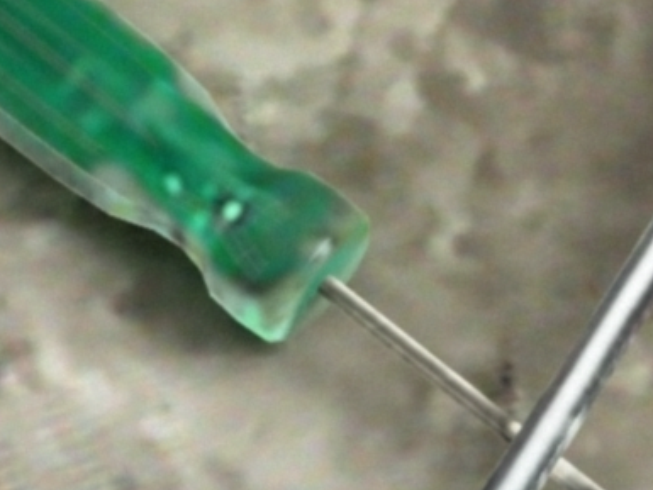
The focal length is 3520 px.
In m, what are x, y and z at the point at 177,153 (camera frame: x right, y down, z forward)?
(-0.024, -0.015, 0.573)

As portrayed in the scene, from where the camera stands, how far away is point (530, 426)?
1.814 feet

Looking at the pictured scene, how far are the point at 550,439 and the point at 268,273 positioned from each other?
2.08 inches

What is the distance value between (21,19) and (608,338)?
110 millimetres

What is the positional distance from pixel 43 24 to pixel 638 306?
4.24 inches

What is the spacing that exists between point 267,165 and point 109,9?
0.128 ft

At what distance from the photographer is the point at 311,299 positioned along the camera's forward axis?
0.575 metres

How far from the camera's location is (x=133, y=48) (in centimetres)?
58.3

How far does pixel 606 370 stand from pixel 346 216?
0.159 ft

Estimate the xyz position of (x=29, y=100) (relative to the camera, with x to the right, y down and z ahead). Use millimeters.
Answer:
(-49, -24, 578)

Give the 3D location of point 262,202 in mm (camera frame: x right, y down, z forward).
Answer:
(-10, -7, 567)

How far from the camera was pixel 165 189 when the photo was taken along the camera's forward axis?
0.574 meters

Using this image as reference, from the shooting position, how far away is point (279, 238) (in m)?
0.564

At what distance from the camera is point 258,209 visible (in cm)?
56.7

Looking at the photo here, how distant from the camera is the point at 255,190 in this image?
1.869 ft

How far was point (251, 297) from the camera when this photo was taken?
56.7 centimetres

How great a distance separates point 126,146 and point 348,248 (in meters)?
0.040

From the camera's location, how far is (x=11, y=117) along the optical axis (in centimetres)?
58.4
